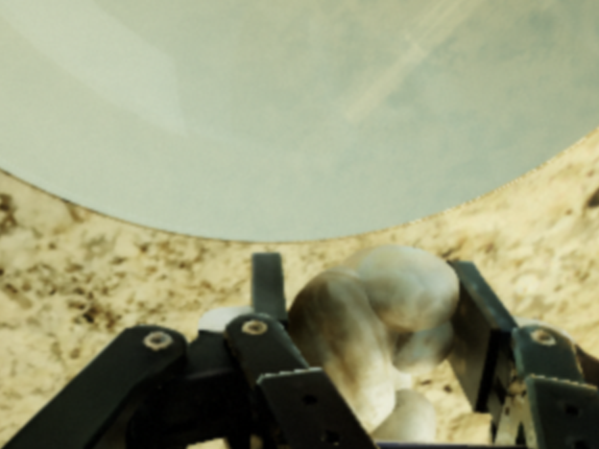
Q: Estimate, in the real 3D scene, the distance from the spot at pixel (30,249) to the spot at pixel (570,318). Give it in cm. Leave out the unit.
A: 34.1
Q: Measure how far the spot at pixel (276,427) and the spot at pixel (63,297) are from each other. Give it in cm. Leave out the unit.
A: 25.1
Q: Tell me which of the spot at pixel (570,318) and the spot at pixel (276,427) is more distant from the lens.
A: spot at pixel (570,318)
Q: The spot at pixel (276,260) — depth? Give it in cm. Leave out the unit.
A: 16.2
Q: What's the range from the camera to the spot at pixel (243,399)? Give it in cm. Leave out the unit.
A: 12.4
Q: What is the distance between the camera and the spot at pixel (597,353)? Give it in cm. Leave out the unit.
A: 47.7
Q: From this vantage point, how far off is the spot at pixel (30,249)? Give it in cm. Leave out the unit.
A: 29.9
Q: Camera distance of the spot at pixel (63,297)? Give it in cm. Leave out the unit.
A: 31.9
